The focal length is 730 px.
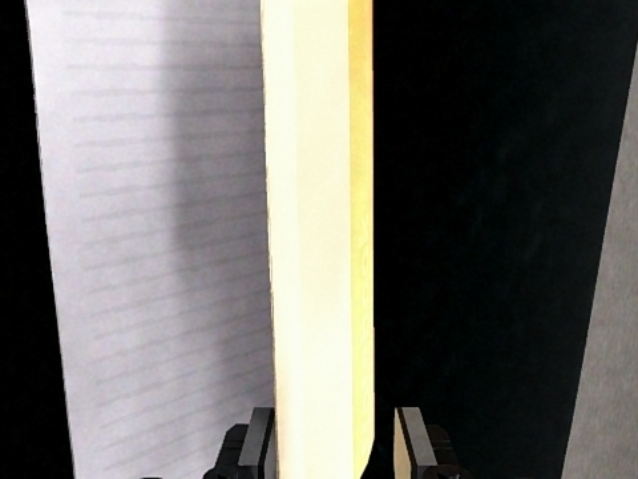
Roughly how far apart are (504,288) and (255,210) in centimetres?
20.6

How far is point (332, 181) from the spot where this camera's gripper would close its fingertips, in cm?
9.6

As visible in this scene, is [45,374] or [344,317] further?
[344,317]

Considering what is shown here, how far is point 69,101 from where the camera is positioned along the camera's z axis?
229 mm

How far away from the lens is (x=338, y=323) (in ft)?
0.916

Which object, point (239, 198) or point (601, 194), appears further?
point (601, 194)

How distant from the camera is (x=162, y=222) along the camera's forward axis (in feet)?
0.848

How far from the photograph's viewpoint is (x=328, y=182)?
261 millimetres

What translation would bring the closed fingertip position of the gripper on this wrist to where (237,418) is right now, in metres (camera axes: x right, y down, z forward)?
(-0.038, 0.012, 0.082)

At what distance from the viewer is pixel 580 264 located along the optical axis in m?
0.507

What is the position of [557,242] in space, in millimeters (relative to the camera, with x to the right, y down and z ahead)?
(157, 2, 479)

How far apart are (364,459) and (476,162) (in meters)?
0.170

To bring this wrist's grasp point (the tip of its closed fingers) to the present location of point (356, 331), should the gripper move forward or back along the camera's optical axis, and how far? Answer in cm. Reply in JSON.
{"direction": "forward", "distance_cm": 8.9}

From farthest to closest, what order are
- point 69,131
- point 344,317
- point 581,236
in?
point 581,236, point 344,317, point 69,131

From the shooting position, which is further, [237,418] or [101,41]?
[237,418]

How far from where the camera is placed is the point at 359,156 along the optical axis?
294 mm

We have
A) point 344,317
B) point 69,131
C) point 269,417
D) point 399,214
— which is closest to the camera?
point 269,417

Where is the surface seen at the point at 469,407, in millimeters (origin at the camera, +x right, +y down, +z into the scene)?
(88, 99, 428)

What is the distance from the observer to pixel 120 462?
26.0 centimetres

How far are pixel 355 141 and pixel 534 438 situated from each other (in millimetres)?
300

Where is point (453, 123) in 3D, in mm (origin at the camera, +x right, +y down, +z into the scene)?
(70, -60, 378)

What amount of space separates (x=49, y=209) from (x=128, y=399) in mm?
74

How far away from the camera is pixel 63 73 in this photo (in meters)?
0.226

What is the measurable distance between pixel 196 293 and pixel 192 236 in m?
0.022

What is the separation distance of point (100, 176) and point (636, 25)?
0.429 m

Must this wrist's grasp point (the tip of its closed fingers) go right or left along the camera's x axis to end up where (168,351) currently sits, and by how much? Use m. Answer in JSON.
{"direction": "left", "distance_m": 0.060}

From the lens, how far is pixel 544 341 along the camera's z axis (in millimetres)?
484
